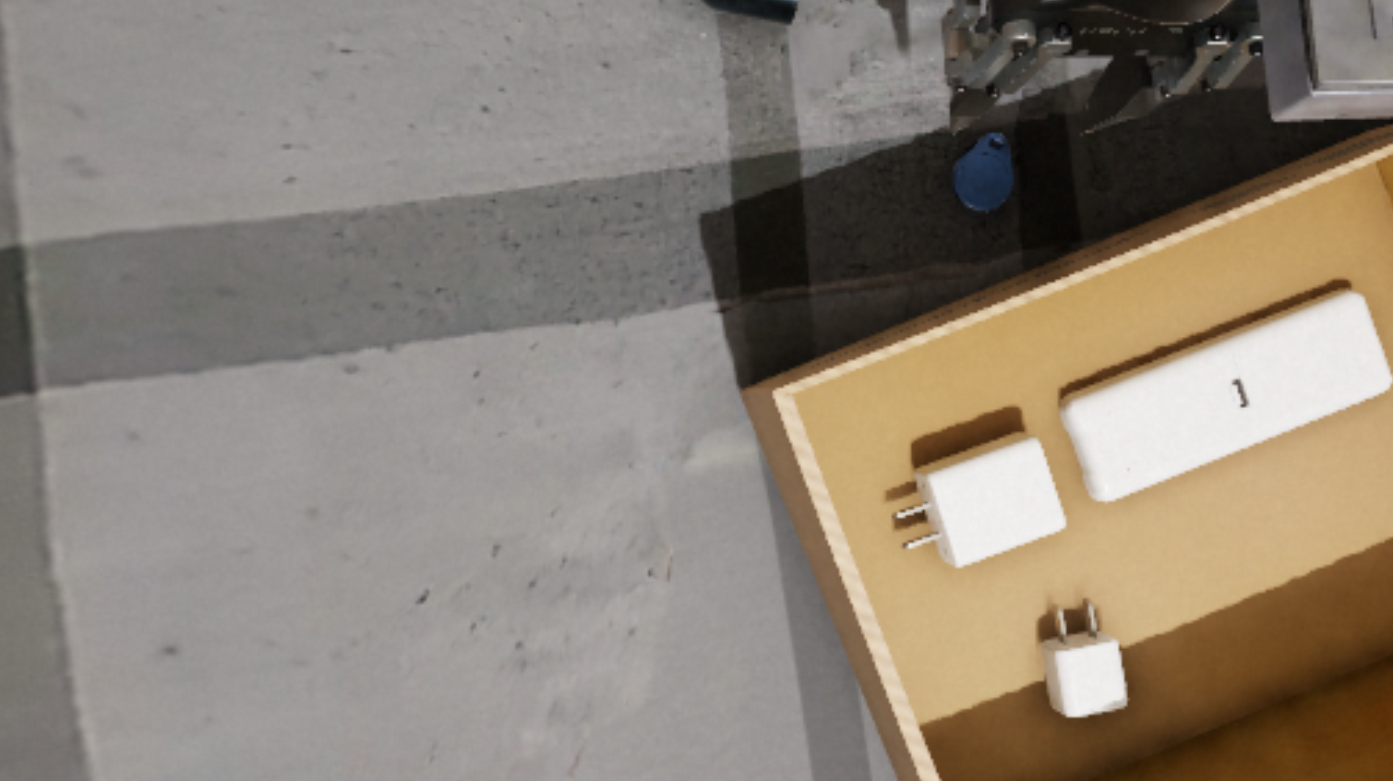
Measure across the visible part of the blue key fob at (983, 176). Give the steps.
Physical size ~ 3.1 cm
Edges: (983, 138), (983, 213)
Apparent size = 213 - 138 = 75 px
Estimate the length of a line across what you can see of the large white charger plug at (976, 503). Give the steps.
Physical size ~ 5.2 cm
Edges: (928, 521), (1051, 476)
Apparent size = sqrt((1051 - 928)**2 + (521 - 476)**2) = 131 px
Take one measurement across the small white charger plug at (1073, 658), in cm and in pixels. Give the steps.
Physical size ~ 3.0 cm
Edges: (1044, 664), (1118, 651)
Apparent size = sqrt((1118 - 1044)**2 + (664 - 651)**2) = 75 px
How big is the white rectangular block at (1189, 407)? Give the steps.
Physical size ~ 13.7 cm
Edges: (1077, 452), (1376, 333)
Apparent size = sqrt((1376 - 1077)**2 + (452 - 333)**2) = 322 px
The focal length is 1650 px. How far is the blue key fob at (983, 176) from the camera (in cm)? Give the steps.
Depth = focal length * physical size / apparent size = 1650 * 3.1 / 75 = 68.2 cm
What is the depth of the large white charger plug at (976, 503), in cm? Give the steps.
Depth = focal length * physical size / apparent size = 1650 * 5.2 / 131 = 65.5 cm
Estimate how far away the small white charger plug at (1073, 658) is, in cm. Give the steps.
Depth = focal length * physical size / apparent size = 1650 * 3.0 / 75 = 66.0 cm
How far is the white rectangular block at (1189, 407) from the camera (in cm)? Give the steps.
Depth = focal length * physical size / apparent size = 1650 * 13.7 / 322 = 70.2 cm
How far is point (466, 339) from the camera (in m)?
0.65
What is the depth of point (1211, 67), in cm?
54.9
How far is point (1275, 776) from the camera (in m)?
0.62
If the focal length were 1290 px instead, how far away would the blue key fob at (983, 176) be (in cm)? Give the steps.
Depth = focal length * physical size / apparent size = 1290 * 3.1 / 75 = 53.3 cm
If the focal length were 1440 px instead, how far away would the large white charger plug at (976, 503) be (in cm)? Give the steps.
Depth = focal length * physical size / apparent size = 1440 * 5.2 / 131 = 57.2 cm
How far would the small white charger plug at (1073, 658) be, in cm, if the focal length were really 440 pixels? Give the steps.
Depth = focal length * physical size / apparent size = 440 * 3.0 / 75 = 17.6 cm
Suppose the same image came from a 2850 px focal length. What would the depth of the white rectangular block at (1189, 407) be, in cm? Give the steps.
Depth = focal length * physical size / apparent size = 2850 * 13.7 / 322 = 121.3 cm
